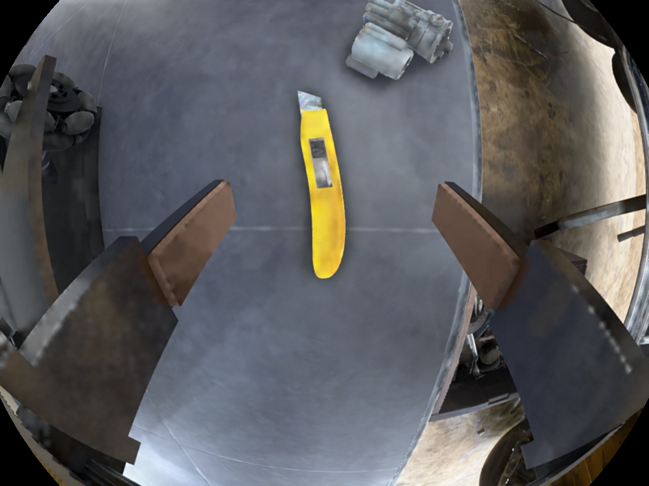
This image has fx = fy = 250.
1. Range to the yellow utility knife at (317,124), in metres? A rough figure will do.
Roughly 0.17 m
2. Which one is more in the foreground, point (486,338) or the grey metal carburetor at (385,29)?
The grey metal carburetor at (385,29)
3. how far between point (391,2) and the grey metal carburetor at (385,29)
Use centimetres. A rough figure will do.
Roughly 3 cm
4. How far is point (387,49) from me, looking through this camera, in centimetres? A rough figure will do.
Roughly 13 cm
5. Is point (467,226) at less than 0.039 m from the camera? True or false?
False
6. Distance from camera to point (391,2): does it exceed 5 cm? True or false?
True
